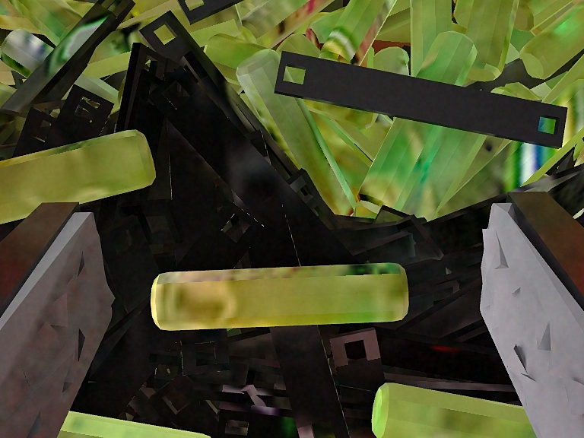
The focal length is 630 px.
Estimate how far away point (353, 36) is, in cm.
13.2
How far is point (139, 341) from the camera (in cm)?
10.2
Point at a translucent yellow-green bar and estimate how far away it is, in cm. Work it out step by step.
Pixel: (303, 284)
Endpoints: (150, 302), (408, 291)
Apparent size = √((408 − 150)² + (302 − 291)²) = 258 px
Physical size ≈ 3.8 cm
Distance = focal length × physical size / apparent size = 630 × 3.8 / 258 = 9.3 cm
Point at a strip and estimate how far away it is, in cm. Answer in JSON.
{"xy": [357, 90], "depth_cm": 11.3}
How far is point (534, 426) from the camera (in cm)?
6.0
